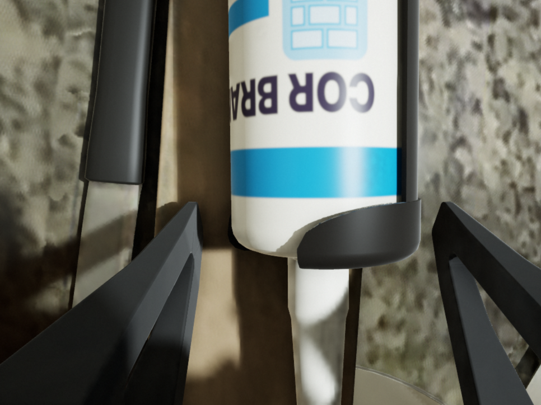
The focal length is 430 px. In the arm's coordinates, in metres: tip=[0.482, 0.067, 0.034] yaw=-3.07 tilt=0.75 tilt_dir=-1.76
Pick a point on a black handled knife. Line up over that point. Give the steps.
Black handled knife: at (122, 52)
Going straight down, the gripper lands at: (306, 211)
Gap right in the image ≈ -0.057 m
Gap up in the image ≈ 0.051 m
Image right, in the arm's axes = (cos(yaw), sin(yaw)) = (cos(-3.07), sin(-3.07)) = (-0.997, -0.072)
Image up, in the arm's axes = (-sin(yaw), cos(yaw)) = (0.072, -0.997)
Move = gap right × image right + gap up × image up = -0.057 × (-0.997, -0.072) + 0.051 × (0.072, -0.997) = (0.061, -0.047) m
Target = tip + move = (0.482, 0.067) + (0.061, -0.047) = (0.543, 0.020) m
Length of the move = √(0.061² + (-0.047)²) = 0.077 m
Lined up to begin with (within 0.02 m)? 0.077 ≥ 0.02, so no
